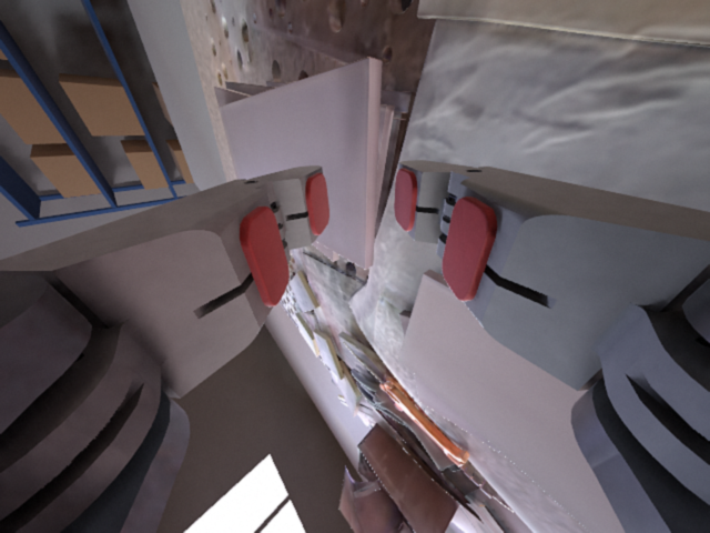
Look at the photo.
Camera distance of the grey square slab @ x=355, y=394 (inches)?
19 inches
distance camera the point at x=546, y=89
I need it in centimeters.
9 centimeters
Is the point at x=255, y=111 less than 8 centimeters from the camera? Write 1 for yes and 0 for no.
0
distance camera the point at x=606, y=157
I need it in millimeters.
89 millimeters
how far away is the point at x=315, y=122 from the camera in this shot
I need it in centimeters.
14 centimeters
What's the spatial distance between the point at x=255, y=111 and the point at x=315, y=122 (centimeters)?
10 centimeters
